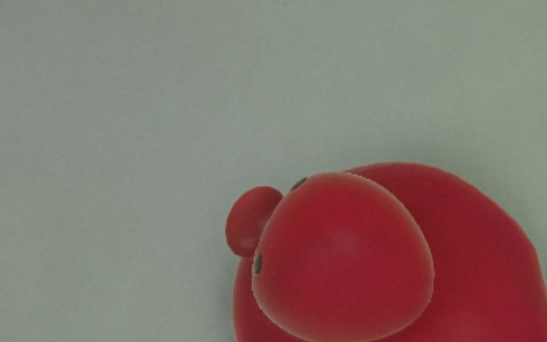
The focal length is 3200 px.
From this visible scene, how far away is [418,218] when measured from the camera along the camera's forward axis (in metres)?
0.506

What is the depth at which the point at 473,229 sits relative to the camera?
50.7 cm

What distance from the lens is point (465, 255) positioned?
19.84 inches

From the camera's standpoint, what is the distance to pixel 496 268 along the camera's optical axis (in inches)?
19.87

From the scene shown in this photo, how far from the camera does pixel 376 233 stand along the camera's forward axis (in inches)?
18.85

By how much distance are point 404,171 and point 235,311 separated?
1.38 inches

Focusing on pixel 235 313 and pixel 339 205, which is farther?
pixel 235 313

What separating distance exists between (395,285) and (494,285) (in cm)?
2.8

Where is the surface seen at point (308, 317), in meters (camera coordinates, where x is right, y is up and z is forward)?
(0.005, -0.022, 0.484)

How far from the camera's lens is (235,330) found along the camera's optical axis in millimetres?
514

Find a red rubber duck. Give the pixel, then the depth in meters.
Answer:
(372, 255), 0.478 meters

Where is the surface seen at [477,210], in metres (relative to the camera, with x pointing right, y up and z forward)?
(0.033, -0.006, 0.509)

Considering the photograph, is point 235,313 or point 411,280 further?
point 235,313

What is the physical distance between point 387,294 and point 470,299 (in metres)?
0.024

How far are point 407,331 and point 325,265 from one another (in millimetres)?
26

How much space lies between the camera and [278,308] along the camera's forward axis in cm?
48.7

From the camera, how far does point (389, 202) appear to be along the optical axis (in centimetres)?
48.4
